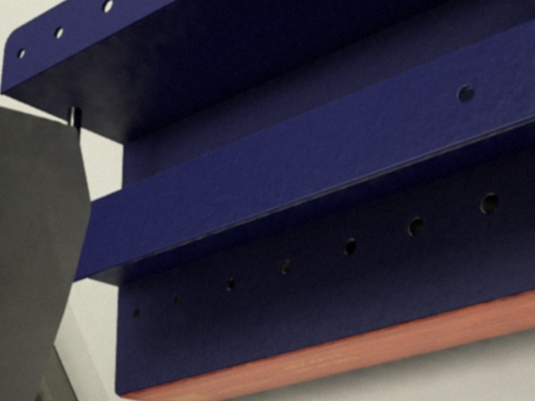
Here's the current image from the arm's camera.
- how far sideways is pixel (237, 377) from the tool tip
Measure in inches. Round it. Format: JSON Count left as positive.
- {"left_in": 1}
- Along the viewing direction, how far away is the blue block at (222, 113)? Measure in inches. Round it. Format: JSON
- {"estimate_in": 12}
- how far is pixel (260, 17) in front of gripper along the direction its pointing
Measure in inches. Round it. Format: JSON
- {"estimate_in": 6}
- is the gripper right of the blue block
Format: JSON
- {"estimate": true}
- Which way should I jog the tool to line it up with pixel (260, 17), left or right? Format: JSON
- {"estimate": "left"}
